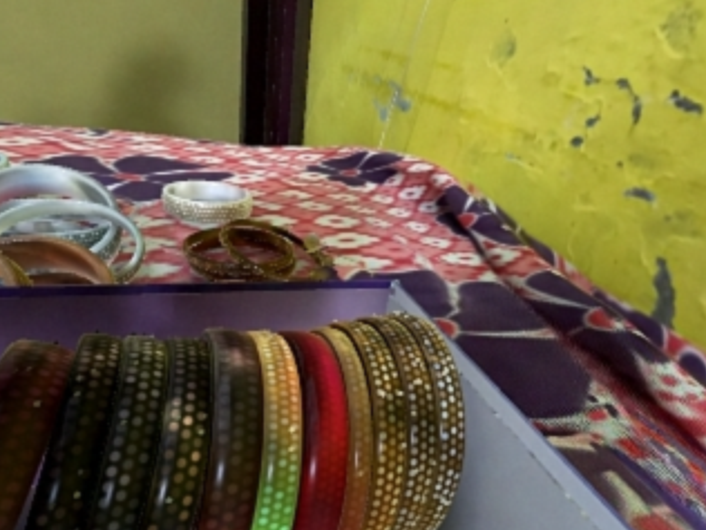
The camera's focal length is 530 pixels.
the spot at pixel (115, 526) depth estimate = 0.101 metres
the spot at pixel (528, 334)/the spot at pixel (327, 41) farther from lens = the spot at pixel (327, 41)
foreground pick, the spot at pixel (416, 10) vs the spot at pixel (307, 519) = the spot at pixel (307, 519)
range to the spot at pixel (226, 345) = 0.126 metres
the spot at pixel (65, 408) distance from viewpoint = 0.108 metres
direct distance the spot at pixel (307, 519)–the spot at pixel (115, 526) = 0.035 metres
